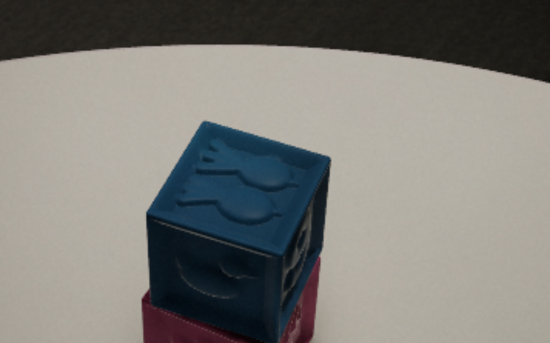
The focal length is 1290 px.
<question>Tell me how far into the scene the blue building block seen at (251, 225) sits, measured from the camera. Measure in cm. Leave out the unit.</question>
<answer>46.8</answer>
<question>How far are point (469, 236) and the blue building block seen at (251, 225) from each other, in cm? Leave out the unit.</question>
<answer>17.3</answer>
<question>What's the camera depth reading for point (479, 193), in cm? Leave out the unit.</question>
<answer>62.8</answer>
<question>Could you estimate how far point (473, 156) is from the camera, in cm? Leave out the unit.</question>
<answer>64.6</answer>
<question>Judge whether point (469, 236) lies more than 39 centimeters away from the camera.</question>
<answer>Yep</answer>
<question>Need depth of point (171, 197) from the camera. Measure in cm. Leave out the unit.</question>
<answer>47.4</answer>
